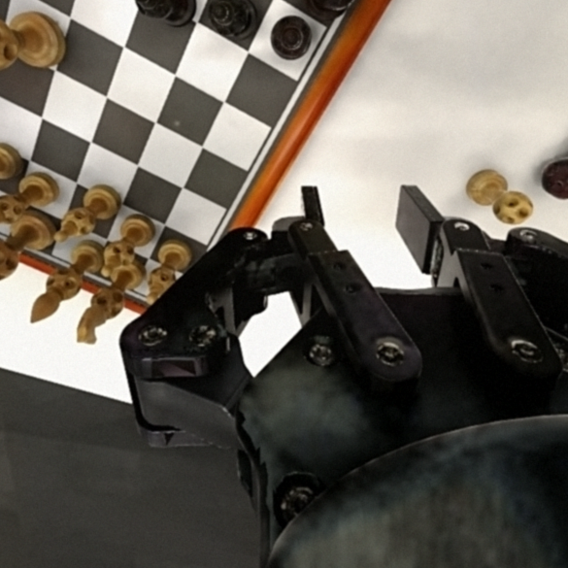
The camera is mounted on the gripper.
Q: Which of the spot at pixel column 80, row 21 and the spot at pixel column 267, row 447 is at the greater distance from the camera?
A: the spot at pixel column 80, row 21
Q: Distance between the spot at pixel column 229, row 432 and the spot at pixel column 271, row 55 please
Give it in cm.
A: About 23.6 centimetres, straight-line.
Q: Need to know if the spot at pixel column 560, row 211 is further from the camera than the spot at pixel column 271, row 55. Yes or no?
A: Yes.
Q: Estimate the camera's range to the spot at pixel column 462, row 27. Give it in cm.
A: Its depth is about 23.1 centimetres.
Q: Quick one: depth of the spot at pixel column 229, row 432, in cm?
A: 8.2 centimetres.
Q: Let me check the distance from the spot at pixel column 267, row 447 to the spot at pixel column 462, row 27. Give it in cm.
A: approx 29.4 centimetres
